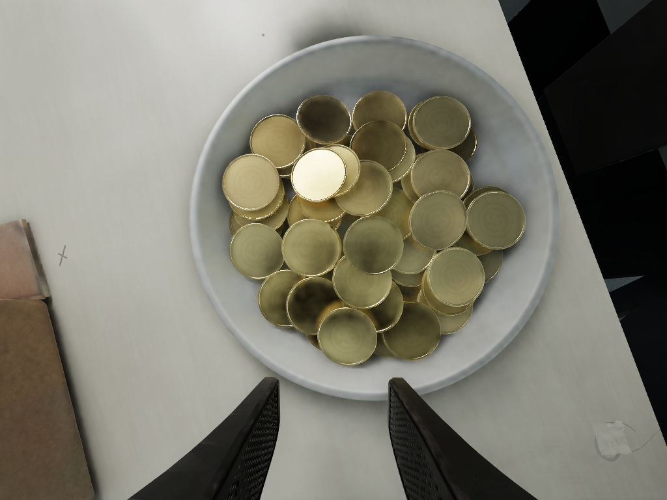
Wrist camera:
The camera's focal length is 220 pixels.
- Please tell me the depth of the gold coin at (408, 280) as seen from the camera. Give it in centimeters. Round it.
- It's 13 cm away.
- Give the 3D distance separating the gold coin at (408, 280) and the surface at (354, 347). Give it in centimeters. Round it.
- My estimate is 5 cm.
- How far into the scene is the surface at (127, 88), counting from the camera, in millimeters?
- Somewhere near 148 mm.
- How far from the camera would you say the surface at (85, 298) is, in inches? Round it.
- 6 in from the camera.
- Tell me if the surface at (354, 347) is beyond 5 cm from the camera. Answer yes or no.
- yes
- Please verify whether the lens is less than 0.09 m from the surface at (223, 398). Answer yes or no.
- no
